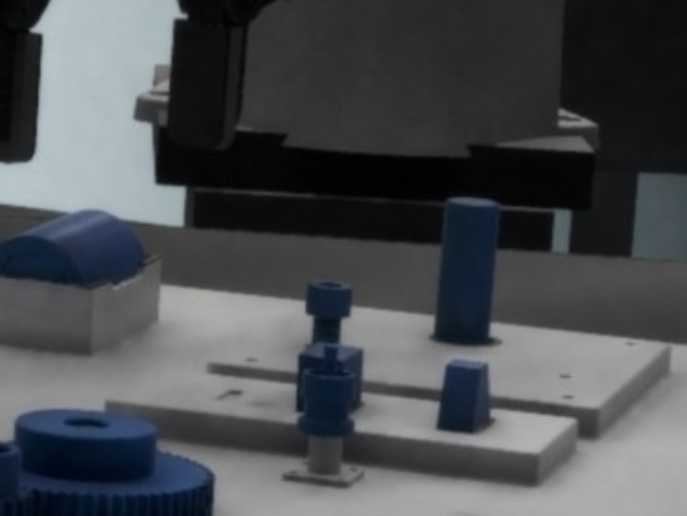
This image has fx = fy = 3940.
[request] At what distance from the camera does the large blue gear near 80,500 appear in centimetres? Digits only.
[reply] 91.1
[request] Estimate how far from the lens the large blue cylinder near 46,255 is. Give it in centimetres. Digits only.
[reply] 113.2
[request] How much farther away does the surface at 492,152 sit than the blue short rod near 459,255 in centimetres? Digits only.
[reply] 39.7
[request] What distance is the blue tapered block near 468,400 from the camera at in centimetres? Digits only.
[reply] 102.0
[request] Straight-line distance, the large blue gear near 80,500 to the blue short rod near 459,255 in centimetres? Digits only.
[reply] 25.2
